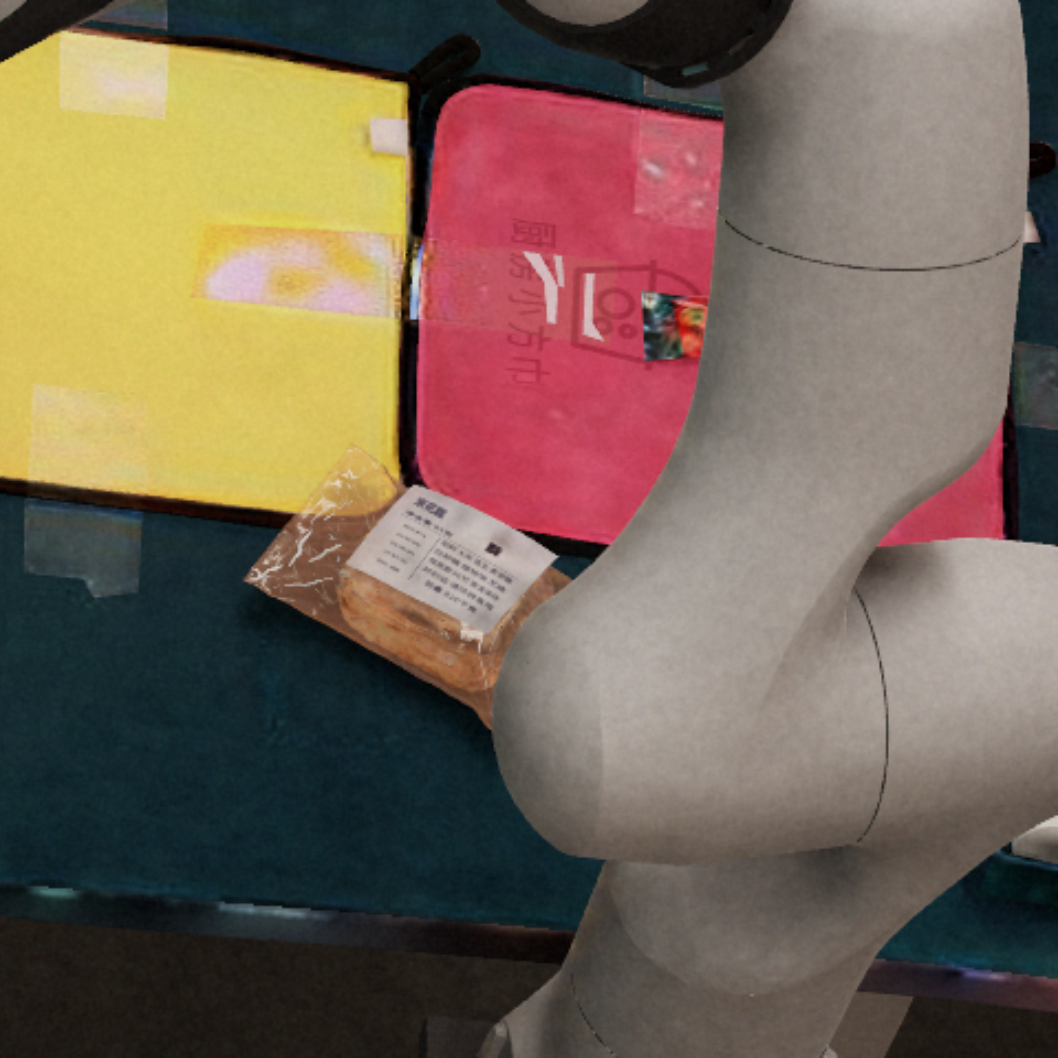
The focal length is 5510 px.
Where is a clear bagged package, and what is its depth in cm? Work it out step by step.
Location: (386, 543)
Edges: (370, 649), (458, 502)
Apparent span = sqrt((458 - 370)^2 + (649 - 502)^2) = 171 px
Actual span: about 7.9 cm
Distance = focal length * actual span / apparent span = 5510 * 7.9 / 171 = 254.6 cm
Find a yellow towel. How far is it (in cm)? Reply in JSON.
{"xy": [155, 252], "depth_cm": 258.5}
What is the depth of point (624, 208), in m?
2.660
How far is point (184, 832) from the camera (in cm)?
238.6
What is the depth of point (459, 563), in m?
2.449
